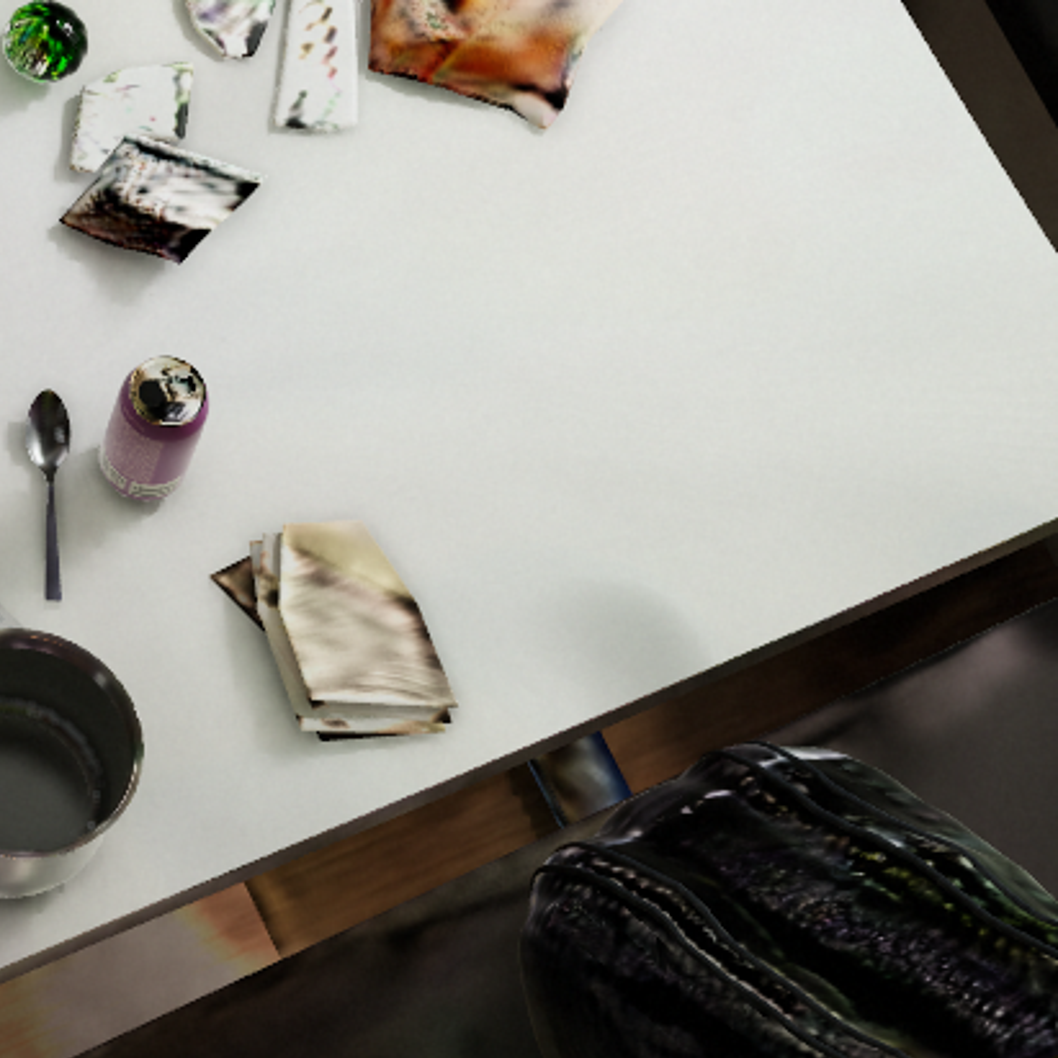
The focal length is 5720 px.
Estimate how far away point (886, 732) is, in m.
4.428
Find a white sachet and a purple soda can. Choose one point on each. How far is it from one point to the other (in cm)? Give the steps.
White sachet: at (323, 93), depth ≈ 432.8 cm
Purple soda can: at (178, 402), depth ≈ 407.0 cm
Gap across the image ≈ 26.6 cm
Depth gap = 432.8 − 407.0 = 25.8 cm
Total distance = √(gap across the image² + depth gap²) = √(26.6² + 25.8²) = 37.1 cm
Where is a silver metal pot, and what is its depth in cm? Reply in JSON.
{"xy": [27, 796], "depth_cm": 404.8}
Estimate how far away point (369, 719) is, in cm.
411.2
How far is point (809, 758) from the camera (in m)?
4.212
